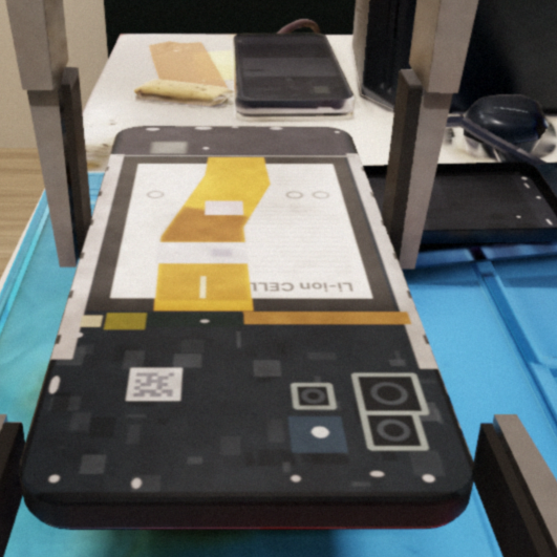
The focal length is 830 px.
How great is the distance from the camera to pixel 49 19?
0.561ft

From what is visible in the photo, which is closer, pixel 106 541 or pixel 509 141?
pixel 106 541

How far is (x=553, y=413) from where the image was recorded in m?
0.304

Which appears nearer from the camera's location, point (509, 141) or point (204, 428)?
point (204, 428)

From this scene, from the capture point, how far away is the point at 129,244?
0.639ft

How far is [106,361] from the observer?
0.155 meters

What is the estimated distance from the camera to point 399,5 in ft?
1.844

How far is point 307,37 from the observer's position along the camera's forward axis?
0.708 m

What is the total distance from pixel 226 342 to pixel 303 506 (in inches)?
1.71

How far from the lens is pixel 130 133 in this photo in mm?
257

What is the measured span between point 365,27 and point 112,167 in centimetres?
41.8

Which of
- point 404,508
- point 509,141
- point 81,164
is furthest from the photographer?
point 509,141

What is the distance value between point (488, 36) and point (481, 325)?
27.5 cm

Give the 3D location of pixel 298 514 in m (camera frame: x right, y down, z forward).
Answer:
(0.003, 0.037, 0.128)

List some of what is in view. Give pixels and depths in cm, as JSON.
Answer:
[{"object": "black phone cover", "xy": [505, 213], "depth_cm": 41.4}, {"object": "pale yellow block", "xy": [172, 89], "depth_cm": 59.3}]

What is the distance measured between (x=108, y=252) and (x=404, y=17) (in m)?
0.423

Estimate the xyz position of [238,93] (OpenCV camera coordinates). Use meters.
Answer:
(-0.028, -0.128, 0.578)

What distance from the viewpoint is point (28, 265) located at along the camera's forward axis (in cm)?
38.9
